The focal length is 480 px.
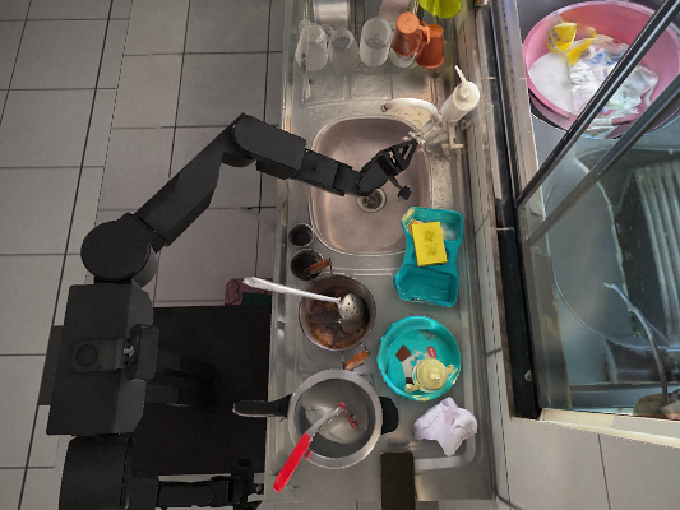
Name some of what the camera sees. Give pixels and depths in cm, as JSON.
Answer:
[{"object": "metal pressure cooker", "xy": [379, 417], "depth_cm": 97.4}, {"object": "metal cookware", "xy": [329, 404], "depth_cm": 106.3}, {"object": "sliding window", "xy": [498, 124], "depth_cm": 115.4}, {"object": "metal skimmer", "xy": [351, 311], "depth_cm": 117.8}, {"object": "metal pot", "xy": [324, 334], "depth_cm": 119.3}, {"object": "teal soap tray", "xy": [425, 279], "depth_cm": 122.3}]

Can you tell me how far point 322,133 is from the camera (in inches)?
54.07

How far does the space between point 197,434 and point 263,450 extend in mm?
249

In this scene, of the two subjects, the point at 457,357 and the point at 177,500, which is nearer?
the point at 457,357

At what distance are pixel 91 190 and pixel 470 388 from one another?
6.627ft

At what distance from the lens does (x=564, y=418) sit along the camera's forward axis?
81.1 cm

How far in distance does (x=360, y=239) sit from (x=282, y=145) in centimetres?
40.3

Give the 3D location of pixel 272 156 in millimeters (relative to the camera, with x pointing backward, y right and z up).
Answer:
(-1081, -149, 220)

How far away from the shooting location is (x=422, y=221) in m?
1.274

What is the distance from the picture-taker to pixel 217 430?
5.785 ft

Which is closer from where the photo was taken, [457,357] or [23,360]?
[457,357]

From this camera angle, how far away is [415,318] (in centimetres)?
115.8

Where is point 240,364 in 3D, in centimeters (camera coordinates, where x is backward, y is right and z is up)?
(-183.3, -37.2, -41.0)

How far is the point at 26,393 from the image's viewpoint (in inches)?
81.43

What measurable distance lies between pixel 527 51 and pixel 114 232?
4.466 ft

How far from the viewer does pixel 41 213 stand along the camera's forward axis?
91.41 inches

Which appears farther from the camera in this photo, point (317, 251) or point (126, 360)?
point (317, 251)

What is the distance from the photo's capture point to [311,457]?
3.146ft
